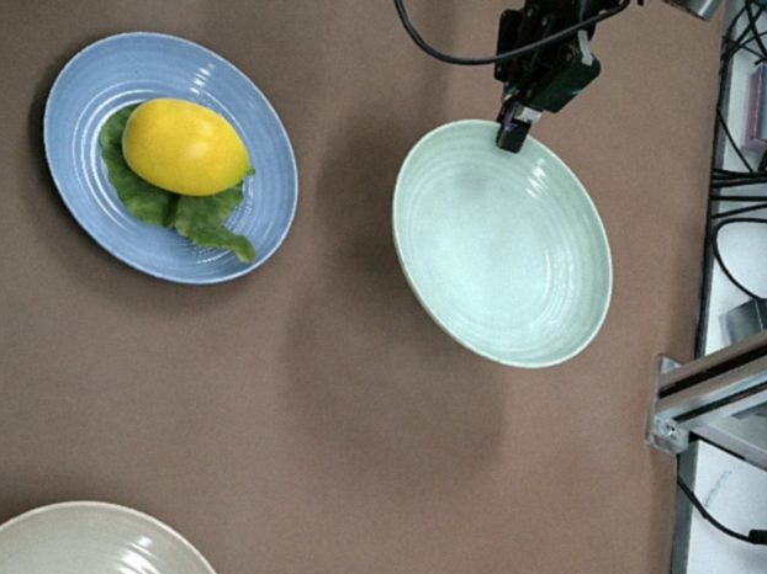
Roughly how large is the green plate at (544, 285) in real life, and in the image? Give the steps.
Actual size ≈ 19.8 cm
Edges: (442, 125), (560, 361)
Size in pixels = sqrt((560 - 442)^2 + (361 - 125)^2) = 264 px
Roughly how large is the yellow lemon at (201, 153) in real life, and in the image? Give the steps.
Actual size ≈ 9.7 cm
Edges: (125, 128), (254, 171)
Size in pixels = sqrt((254 - 125)^2 + (171 - 128)^2) = 136 px
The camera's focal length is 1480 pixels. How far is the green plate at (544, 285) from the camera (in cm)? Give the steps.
Depth = focal length * actual size / size in pixels = 1480 * 19.8 / 264 = 111.0 cm
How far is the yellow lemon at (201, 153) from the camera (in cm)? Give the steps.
Depth = focal length * actual size / size in pixels = 1480 * 9.7 / 136 = 105.6 cm
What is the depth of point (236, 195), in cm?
111.7
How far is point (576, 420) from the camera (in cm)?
124.8
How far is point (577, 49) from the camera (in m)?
1.078
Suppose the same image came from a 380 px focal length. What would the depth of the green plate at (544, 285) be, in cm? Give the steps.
Depth = focal length * actual size / size in pixels = 380 * 19.8 / 264 = 28.5 cm
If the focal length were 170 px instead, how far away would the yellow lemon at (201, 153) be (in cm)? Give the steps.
Depth = focal length * actual size / size in pixels = 170 * 9.7 / 136 = 12.1 cm
